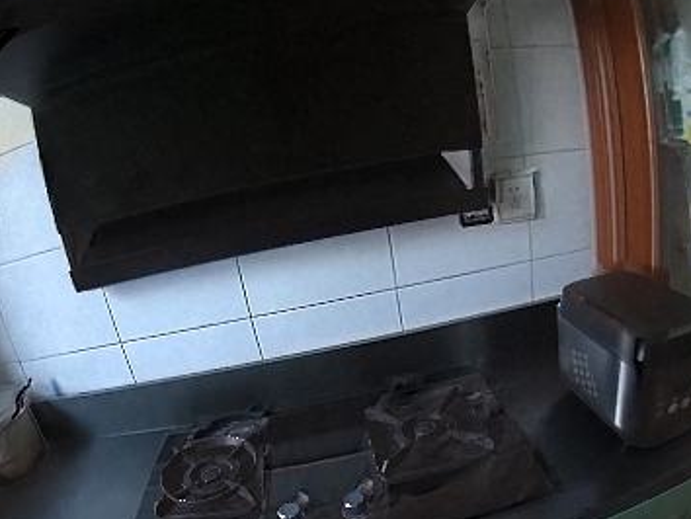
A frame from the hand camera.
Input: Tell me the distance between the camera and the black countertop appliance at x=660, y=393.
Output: About 58.3 cm
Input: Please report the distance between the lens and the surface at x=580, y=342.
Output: About 76.7 cm
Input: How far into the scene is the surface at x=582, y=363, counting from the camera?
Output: About 76.9 cm
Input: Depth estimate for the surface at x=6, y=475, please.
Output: About 83.0 cm
